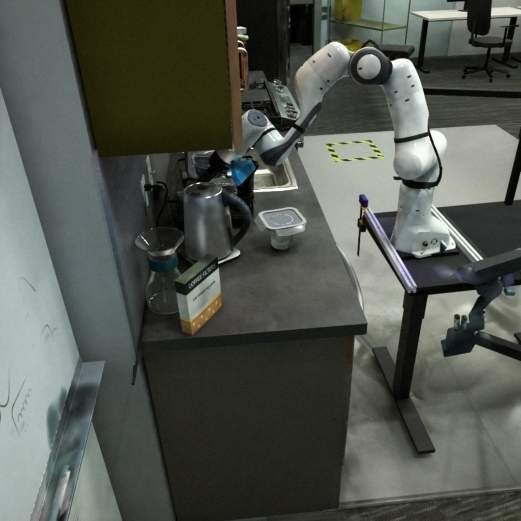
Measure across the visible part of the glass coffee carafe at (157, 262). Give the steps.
Actual size ~ 23.7 cm
Edges: (154, 311), (160, 227)
Size in pixels = sqrt((160 - 154)**2 + (311 - 227)**2) = 84 px
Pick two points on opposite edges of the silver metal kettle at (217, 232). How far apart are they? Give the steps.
Actual size ~ 24.6 cm
Edges: (210, 182), (222, 259)
Size in pixels = sqrt((222 - 210)**2 + (259 - 182)**2) = 78 px
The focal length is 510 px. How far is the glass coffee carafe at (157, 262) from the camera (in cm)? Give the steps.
Depth = focal length * actual size / size in pixels = 510 * 23.7 / 84 = 143.9 cm
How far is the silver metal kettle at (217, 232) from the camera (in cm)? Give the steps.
Depth = focal length * actual size / size in pixels = 510 * 24.6 / 78 = 160.8 cm
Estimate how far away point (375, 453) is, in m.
2.039
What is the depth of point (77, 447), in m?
1.116
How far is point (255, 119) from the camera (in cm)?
158.2
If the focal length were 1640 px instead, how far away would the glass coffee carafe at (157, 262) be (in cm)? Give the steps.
Depth = focal length * actual size / size in pixels = 1640 * 23.7 / 84 = 462.7 cm
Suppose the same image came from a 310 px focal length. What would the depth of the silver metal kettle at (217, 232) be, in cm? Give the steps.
Depth = focal length * actual size / size in pixels = 310 * 24.6 / 78 = 97.8 cm
